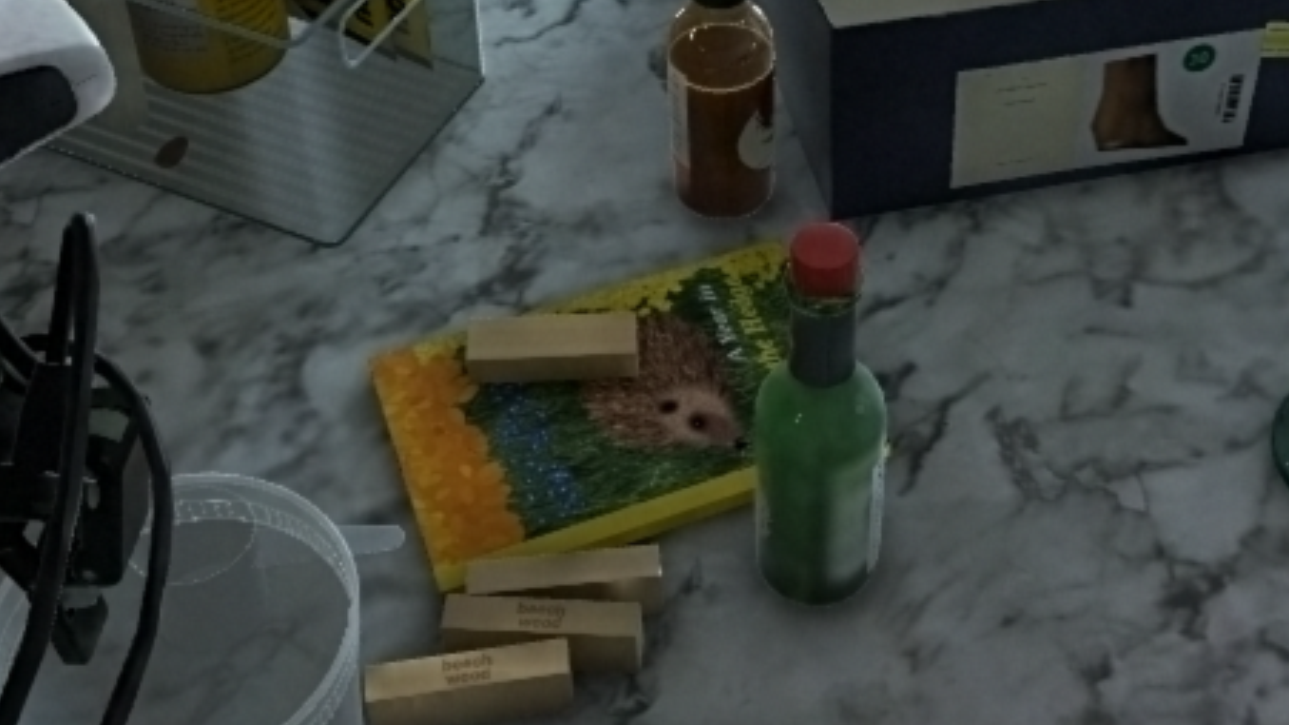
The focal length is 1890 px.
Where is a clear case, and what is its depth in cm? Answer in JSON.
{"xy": [238, 104], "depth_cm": 84.3}
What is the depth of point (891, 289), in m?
0.872
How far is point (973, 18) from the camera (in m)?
0.839
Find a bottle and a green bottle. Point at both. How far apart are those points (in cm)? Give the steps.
Bottle: at (702, 35), depth ~ 83.5 cm
Green bottle: at (836, 438), depth ~ 67.7 cm
Offset across the image ~ 16.4 cm
Depth offset = 83.5 - 67.7 = 15.8 cm
Distance = sqrt(offset across the image**2 + depth offset**2) = sqrt(16.4**2 + 15.8**2) = 22.8 cm
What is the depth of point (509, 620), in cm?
70.9
